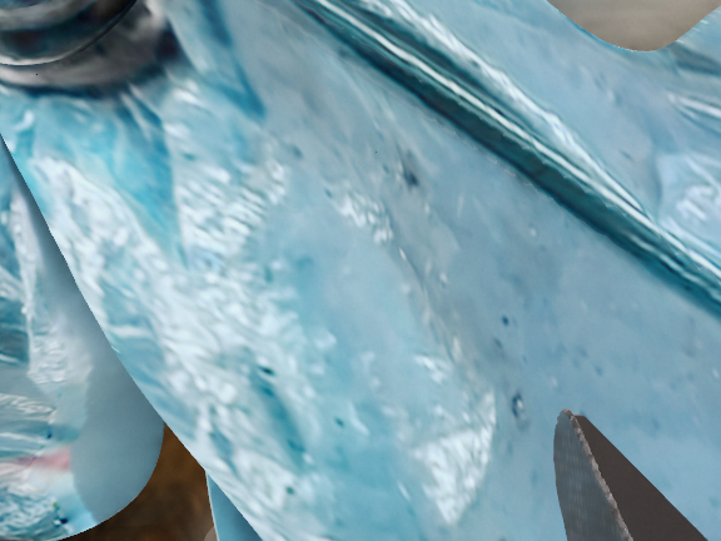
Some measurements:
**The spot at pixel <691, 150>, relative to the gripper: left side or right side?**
Right.

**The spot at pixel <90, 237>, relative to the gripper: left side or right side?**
Left.

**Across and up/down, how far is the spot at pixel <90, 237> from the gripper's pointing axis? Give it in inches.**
Left 1.2 in; down 1.5 in.

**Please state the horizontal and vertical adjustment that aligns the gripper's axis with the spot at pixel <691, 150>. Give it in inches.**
Right 3.6 in; down 1.2 in.

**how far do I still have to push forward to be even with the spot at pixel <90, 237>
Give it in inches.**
Approximately 4.1 in.

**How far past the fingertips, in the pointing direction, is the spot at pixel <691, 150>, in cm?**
Approximately 12.7 cm.

